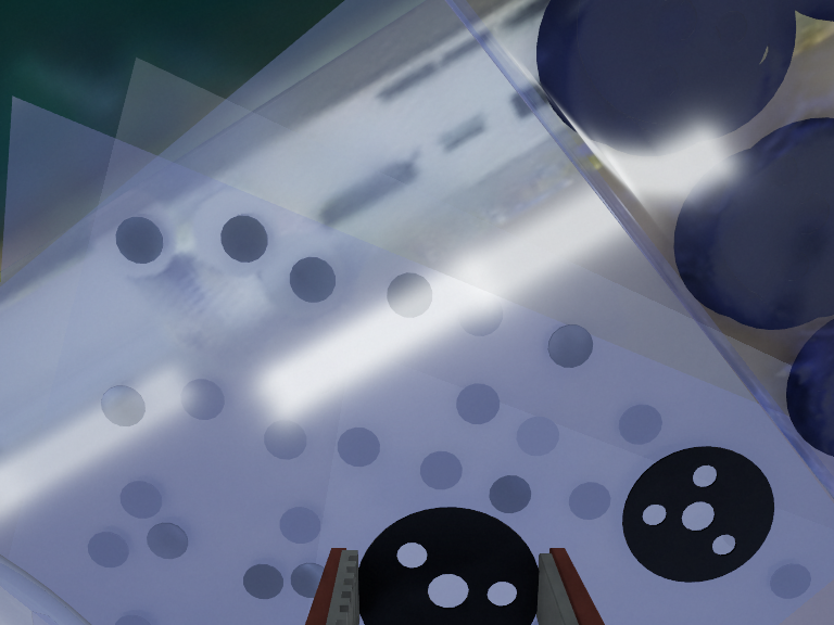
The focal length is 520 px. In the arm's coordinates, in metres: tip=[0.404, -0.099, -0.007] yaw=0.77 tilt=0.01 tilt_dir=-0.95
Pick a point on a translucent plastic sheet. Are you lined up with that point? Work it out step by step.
Translucent plastic sheet: pixel (78, 171)
Spot straight below the gripper: (442, 512)
Gap right in the image ≈ -0.100 m
Gap up in the image ≈ 0.102 m
Image right, in the arm's axes = (cos(yaw), sin(yaw)) = (cos(0.77), sin(0.77)) = (0.718, 0.696)
Image up, in the arm's axes = (-sin(yaw), cos(yaw)) = (-0.696, 0.718)
Move = gap right × image right + gap up × image up = -0.100 × (0.718, 0.696) + 0.102 × (-0.696, 0.718) = (-0.143, 0.004) m
Target = tip + move = (0.404, -0.099) + (-0.143, 0.004) = (0.261, -0.095) m
Length of the move = √((-0.143)² + 0.004²) = 0.143 m
Lined up (within 0.02 m)? 0.143 ≥ 0.02, so no
